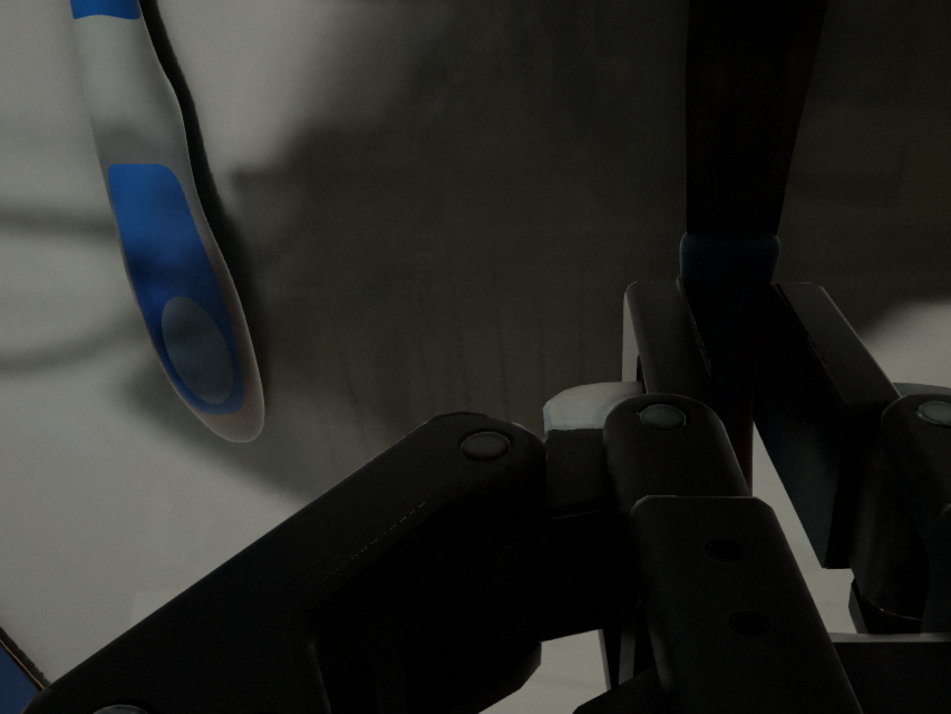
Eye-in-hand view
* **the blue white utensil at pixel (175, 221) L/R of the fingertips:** Left.
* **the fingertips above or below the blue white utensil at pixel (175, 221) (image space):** Below.
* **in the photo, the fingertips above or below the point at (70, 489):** Above.
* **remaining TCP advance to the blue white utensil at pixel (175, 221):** 1.4 cm.
